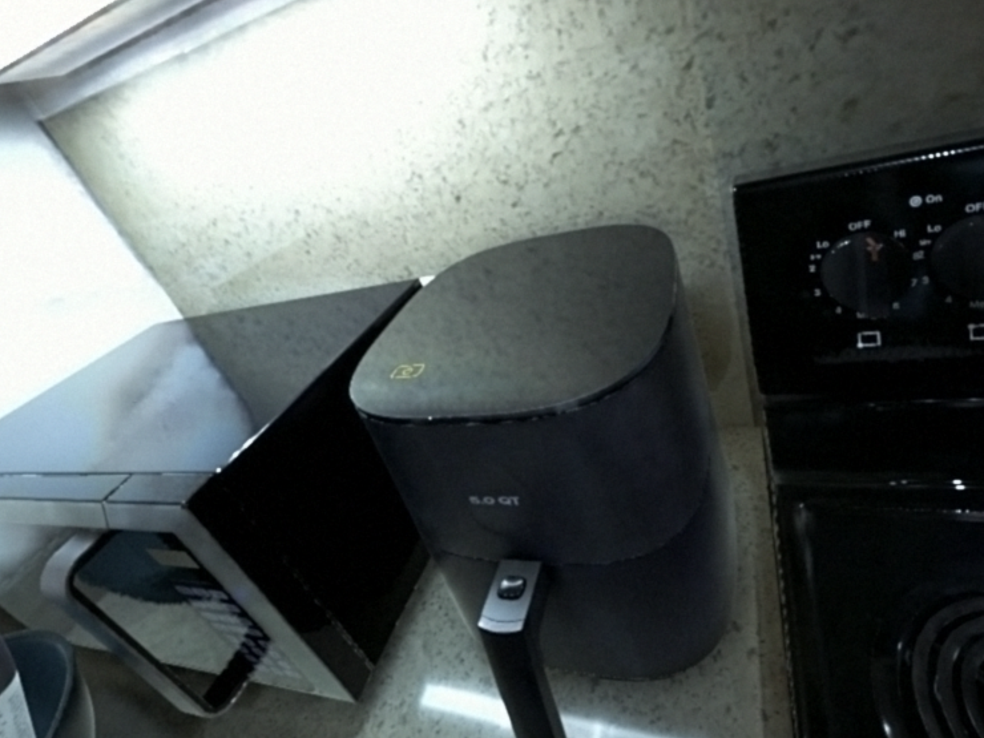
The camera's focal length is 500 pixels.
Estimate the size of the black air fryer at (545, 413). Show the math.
Actual size ≈ 24.3 cm
Endpoints: (379, 453), (704, 375)
Size in pixels = √((704 − 379)² + (453 − 375)²) = 334 px
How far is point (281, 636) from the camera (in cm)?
39.2
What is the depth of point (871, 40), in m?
0.384
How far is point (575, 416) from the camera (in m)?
0.290
